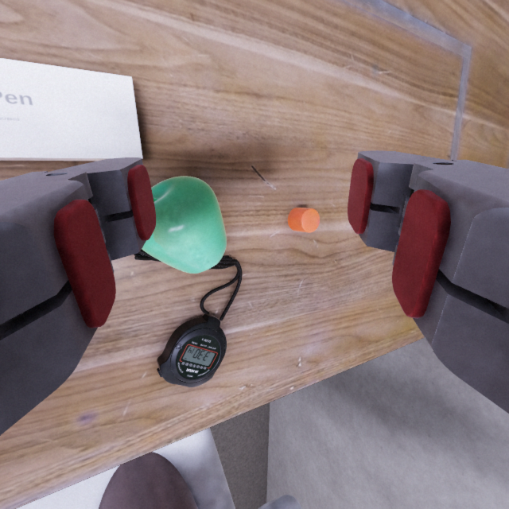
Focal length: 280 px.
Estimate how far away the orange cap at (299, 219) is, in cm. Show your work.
Actual size ≈ 3.5 cm
Edges: (288, 218), (319, 221)
Size in the image = √((319 − 288)² + (221 − 218)²) = 31 px
Distance from the camera = focal length × actual size / size in the image = 280 × 3.5 / 31 = 31.6 cm
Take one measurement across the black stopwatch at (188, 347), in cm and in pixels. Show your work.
Actual size ≈ 5.9 cm
Edges: (170, 336), (219, 366)
Size in the image = √((219 − 170)² + (366 − 336)²) = 57 px
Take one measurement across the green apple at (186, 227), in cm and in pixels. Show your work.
Actual size ≈ 7.2 cm
Edges: (180, 270), (195, 177)
Size in the image = √((195 − 180)² + (270 − 177)²) = 94 px
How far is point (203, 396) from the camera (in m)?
0.299
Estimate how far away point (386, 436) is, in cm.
89.3
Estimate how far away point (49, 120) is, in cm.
18.3
